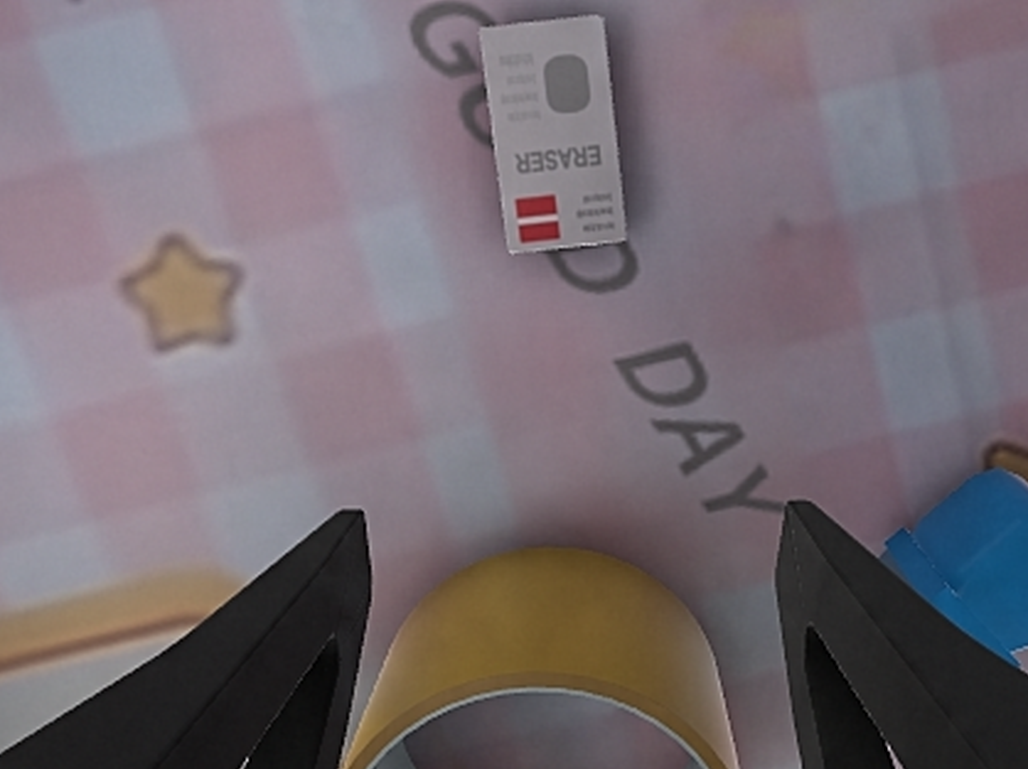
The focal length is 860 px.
Before I go further, how long is the small white block at 552,178? Round it.
I'd say 0.05 m.
Planning a pinch grasp: is the small white block at 552,178 narrower than the 0.058 m finger gap?
Yes
For this image, determine the depth of the small white block at 552,178. Round it.
Maybe 0.18 m.
